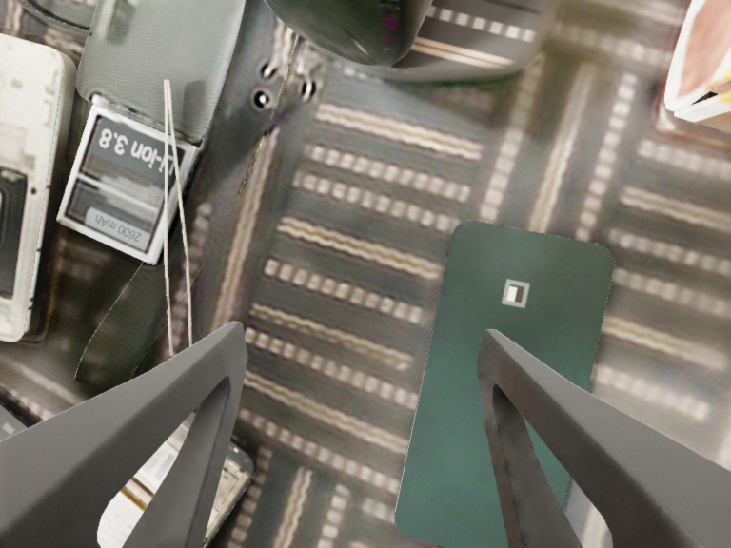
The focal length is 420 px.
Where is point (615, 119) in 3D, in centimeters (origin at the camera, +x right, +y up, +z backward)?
(10.9, 6.8, -18.3)

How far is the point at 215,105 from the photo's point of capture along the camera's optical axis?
193 mm

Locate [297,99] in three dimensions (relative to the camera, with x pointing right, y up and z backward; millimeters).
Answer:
(-31, 80, -192)

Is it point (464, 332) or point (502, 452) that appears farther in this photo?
point (464, 332)

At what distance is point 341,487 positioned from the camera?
0.195 metres

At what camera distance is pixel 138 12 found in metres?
0.191

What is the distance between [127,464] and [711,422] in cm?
22.5

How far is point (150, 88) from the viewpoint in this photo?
0.194 metres

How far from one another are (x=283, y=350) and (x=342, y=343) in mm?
29

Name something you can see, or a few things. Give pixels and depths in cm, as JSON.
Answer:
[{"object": "silver metal tweezers", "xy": [167, 88], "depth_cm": 18.0}]

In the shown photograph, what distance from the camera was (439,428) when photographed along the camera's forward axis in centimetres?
18.7

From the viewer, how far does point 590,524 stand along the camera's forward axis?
0.186 metres

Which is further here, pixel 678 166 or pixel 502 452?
pixel 678 166

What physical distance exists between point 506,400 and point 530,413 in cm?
2.2

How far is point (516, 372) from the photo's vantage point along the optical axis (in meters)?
0.089

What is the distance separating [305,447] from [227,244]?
10.4cm

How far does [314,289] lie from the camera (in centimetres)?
19.5
